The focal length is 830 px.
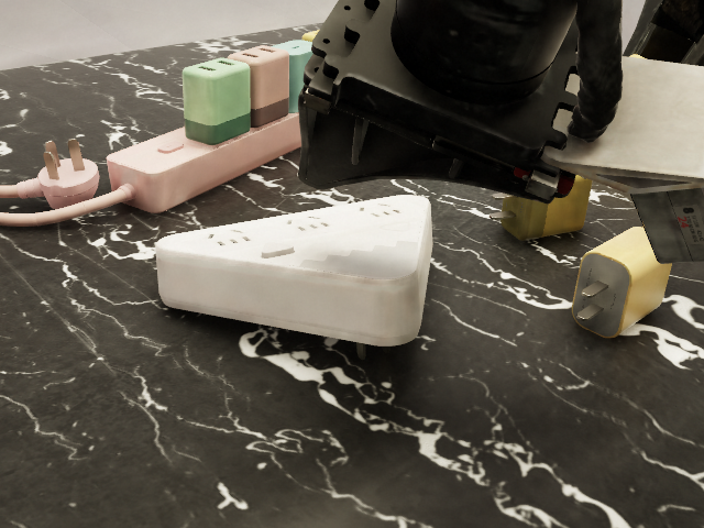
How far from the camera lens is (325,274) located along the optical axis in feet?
1.153

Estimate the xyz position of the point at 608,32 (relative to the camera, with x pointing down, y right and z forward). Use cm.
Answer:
(-6.8, 7.6, 24.3)

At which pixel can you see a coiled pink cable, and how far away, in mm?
(73, 173), 496 mm

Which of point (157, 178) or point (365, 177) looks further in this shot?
point (157, 178)

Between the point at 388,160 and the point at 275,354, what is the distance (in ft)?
0.350

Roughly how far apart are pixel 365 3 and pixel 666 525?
216 mm

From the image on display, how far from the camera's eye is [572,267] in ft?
1.521

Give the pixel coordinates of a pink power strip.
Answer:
(138, 168)

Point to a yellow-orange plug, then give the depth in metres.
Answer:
(622,287), 0.385 metres

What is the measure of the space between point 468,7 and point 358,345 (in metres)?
0.177

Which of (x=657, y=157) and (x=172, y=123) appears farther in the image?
(x=172, y=123)

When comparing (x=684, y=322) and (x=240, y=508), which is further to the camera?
(x=684, y=322)

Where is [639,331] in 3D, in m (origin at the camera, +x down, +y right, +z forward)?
(0.033, 0.142, 0.408)

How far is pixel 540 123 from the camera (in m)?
0.272

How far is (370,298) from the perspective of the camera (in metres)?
0.344

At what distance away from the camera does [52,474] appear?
30.5 cm

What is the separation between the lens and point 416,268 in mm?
352

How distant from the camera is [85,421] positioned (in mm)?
331

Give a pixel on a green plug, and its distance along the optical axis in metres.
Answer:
(229, 116), 0.526 metres

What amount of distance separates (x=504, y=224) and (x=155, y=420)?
0.835 feet

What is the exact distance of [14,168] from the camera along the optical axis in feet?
1.811
